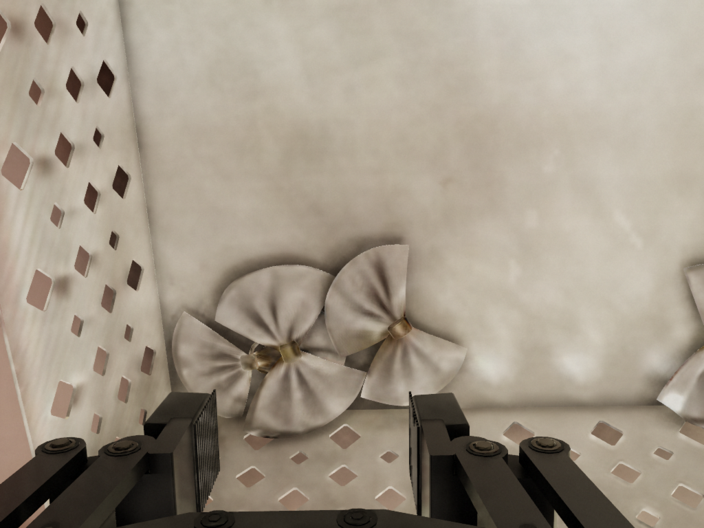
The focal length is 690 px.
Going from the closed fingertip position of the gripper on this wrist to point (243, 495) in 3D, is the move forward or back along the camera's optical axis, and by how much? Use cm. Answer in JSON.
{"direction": "forward", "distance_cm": 3.1}

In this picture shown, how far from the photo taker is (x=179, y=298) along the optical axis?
7.34 inches

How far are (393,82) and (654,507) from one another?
0.384ft

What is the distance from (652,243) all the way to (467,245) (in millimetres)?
48

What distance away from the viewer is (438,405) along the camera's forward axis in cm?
12.5

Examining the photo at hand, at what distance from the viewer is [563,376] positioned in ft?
0.628

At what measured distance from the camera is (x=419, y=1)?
160 mm

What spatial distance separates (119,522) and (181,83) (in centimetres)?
10.4

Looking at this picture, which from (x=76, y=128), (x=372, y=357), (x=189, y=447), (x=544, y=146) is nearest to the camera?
(x=189, y=447)

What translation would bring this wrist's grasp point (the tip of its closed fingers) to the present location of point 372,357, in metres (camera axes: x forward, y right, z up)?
(0.054, 0.013, 0.007)

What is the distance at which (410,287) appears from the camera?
0.602 feet

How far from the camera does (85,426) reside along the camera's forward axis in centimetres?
14.7

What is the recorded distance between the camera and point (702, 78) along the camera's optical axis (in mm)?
164

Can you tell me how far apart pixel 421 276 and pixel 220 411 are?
0.068 meters

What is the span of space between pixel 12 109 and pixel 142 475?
0.222ft

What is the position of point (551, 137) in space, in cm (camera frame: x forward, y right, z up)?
(16.9, 4.9, 3.1)

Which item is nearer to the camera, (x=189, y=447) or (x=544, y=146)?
(x=189, y=447)

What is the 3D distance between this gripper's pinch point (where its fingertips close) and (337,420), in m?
0.057

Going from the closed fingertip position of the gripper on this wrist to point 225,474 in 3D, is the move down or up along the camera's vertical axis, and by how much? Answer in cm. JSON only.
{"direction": "down", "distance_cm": 2.0}

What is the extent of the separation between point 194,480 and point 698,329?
139mm

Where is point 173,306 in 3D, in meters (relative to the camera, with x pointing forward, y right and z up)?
(0.187, -0.049, -0.012)

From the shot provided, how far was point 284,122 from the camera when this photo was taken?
170 mm

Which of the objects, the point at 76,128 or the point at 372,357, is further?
the point at 372,357

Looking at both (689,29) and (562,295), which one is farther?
(562,295)

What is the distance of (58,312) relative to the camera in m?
0.137

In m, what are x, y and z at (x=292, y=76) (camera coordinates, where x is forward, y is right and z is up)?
(0.166, -0.014, 0.045)

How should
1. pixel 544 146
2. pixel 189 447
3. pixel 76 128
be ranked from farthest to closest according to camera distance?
pixel 544 146 > pixel 76 128 > pixel 189 447
